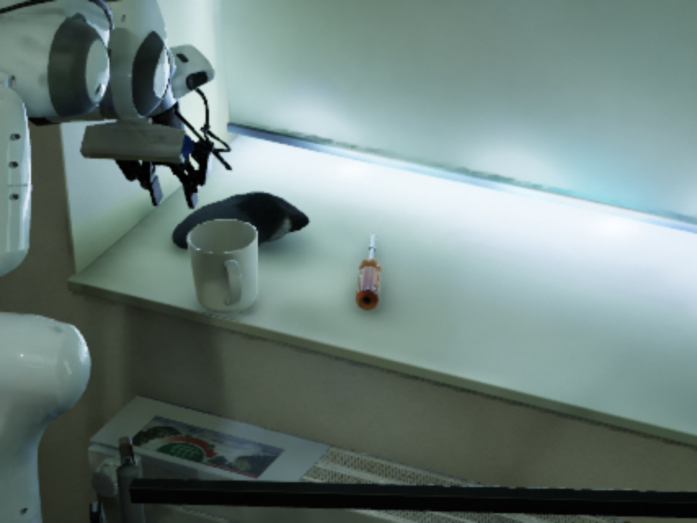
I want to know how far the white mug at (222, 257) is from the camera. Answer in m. roughly 4.05 meters
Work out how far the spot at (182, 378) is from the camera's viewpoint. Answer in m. roughly 4.21 meters
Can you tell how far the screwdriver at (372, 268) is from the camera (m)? roughly 4.14 meters
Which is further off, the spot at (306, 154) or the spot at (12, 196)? the spot at (306, 154)
